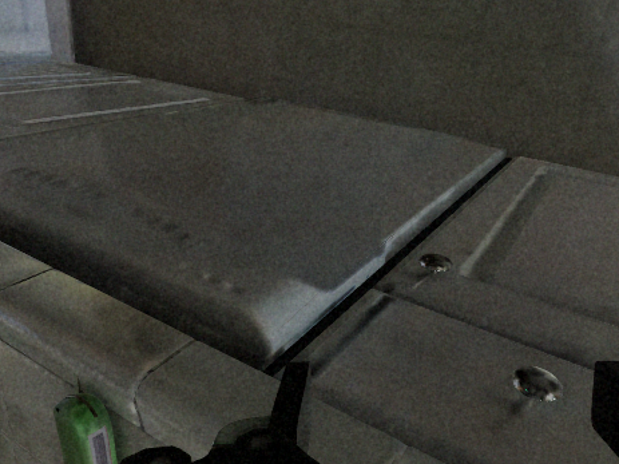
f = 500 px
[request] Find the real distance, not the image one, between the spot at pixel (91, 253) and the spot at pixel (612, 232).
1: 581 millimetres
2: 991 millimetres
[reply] 1
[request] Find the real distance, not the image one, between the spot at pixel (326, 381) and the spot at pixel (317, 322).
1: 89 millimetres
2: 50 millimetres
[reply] 1
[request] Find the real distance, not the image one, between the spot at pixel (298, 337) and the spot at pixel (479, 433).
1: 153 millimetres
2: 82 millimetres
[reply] 1
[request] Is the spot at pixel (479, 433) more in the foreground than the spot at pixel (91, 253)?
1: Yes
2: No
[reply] 1
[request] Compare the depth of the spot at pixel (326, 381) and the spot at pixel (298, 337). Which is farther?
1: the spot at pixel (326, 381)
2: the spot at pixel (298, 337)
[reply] 2
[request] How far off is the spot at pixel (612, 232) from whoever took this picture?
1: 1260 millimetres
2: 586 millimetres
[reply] 2
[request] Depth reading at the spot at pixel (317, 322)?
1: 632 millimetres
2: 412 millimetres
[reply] 2
